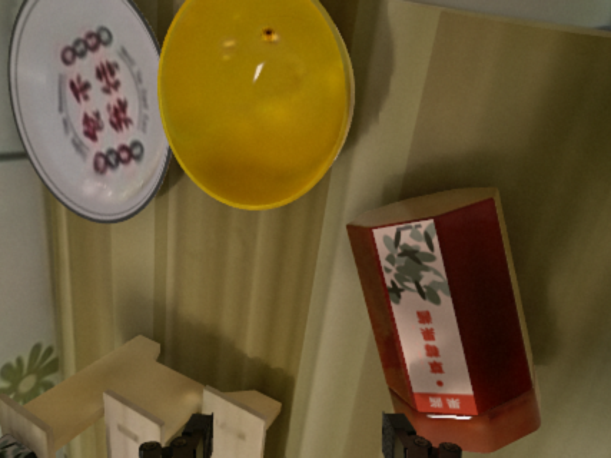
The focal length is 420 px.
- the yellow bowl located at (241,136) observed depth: 10.9in.
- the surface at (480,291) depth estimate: 7.3in.
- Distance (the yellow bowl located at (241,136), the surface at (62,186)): 7.1in.
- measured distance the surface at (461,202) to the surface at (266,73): 5.8in.
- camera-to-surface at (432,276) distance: 7.2in.
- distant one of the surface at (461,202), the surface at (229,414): The surface at (229,414).
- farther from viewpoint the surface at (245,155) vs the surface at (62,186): The surface at (62,186).
